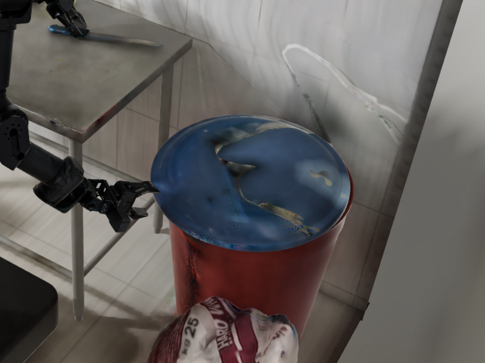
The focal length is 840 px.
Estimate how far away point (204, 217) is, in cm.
229.2
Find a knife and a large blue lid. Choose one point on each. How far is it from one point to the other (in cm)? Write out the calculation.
Knife: at (137, 41), depth ≈ 260.2 cm
Large blue lid: at (294, 196), depth ≈ 232.8 cm
Offset in the image plane ≈ 64.4 cm
Depth offset = 260.2 − 232.8 = 27.4 cm
Distance = √(offset in the image plane² + depth offset²) = √(64.4² + 27.4²) = 70.0 cm
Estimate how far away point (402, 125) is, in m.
2.47
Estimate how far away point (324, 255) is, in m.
2.44
